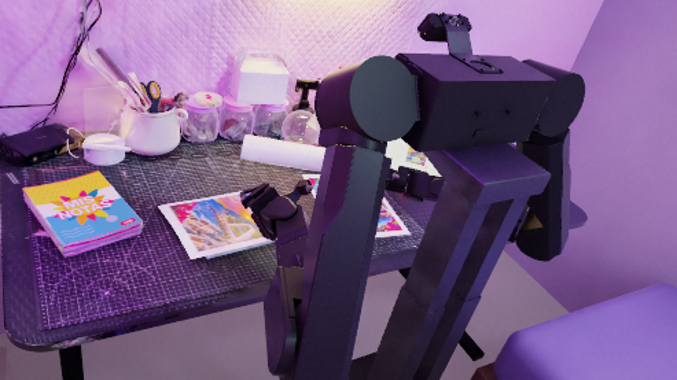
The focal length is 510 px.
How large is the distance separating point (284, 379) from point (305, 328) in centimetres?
8.5

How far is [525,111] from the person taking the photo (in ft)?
2.80

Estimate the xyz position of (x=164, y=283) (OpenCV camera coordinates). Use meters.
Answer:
(-0.350, 0.187, 1.020)

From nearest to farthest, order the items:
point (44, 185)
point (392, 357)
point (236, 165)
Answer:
point (392, 357)
point (44, 185)
point (236, 165)

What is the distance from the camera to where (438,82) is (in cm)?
71.9

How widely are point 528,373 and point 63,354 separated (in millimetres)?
1273

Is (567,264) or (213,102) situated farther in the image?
(567,264)

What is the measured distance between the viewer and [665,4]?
6.255ft

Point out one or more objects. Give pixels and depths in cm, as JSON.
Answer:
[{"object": "colourful notebook", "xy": [66, 210], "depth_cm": 109.4}, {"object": "white gable box", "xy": [262, 88], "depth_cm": 152.1}, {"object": "jar", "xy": [199, 124], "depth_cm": 146.6}, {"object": "black box", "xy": [50, 141], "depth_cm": 128.3}]

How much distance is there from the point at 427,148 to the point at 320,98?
0.597ft

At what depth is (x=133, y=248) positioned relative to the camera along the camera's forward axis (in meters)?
1.08

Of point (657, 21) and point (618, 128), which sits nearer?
point (657, 21)

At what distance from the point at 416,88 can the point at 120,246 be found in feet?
2.36

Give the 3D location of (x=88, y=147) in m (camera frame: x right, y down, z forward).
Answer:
(-0.625, -0.107, 1.273)

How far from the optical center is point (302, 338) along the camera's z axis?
66.2 cm

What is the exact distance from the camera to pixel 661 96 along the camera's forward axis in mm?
1949

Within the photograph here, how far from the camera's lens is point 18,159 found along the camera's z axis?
123.3 centimetres

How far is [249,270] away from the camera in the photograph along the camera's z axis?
110.2cm
